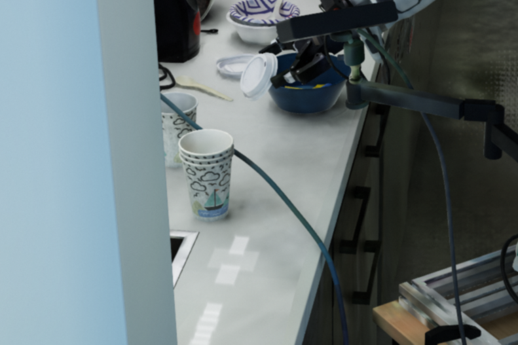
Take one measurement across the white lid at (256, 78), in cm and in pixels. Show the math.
True size ≈ 9.0 cm
Opposite edges: (247, 99), (268, 53)
Size in pixels = sqrt((268 - 247)^2 + (99 - 53)^2) = 51 px
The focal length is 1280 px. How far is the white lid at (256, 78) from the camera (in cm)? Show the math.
Depth = focal length * true size / size in pixels = 1280 * 9.0 / 51 = 225.9 cm
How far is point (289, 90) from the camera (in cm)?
238.5
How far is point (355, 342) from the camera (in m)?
2.569
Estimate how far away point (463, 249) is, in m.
3.562
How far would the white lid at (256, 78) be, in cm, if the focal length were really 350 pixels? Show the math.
Depth = focal length * true size / size in pixels = 350 * 9.0 / 51 = 61.8 cm
